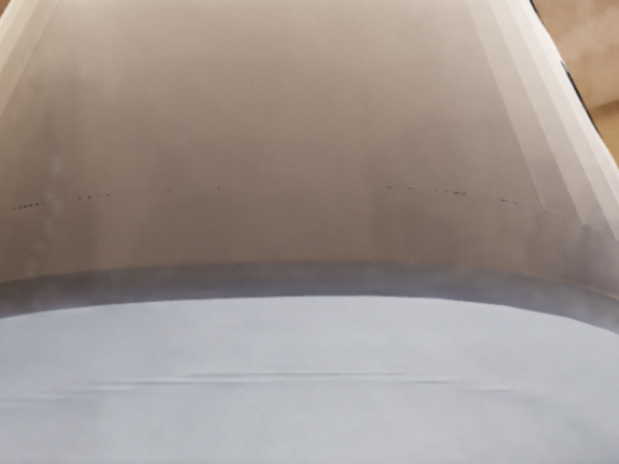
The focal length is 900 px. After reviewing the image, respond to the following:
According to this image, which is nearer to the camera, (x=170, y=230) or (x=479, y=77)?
(x=170, y=230)

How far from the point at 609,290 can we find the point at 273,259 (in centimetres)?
2.5

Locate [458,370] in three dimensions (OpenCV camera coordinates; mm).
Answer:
(11, 10, 66)

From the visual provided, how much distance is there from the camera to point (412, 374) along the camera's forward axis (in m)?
0.07

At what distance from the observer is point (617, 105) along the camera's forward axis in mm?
288

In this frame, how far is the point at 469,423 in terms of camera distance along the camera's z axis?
7.2cm

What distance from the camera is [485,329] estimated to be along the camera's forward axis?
0.06 m

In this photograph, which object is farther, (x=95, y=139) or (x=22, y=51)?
(x=22, y=51)

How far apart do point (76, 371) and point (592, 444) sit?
0.137ft

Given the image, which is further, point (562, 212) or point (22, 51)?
point (22, 51)

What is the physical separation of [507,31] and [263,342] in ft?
0.18

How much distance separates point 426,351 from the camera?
0.07 m

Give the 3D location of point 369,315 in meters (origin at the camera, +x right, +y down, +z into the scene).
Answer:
(0.004, 0.006, 0.063)

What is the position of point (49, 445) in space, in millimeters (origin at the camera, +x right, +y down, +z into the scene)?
(-21, 17, 72)

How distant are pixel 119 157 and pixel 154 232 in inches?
0.44

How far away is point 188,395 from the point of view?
6.9 cm

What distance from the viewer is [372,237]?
6.4 centimetres

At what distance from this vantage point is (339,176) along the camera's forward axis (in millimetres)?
70

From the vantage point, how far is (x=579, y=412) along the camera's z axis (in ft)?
0.23

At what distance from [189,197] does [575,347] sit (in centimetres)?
3.1
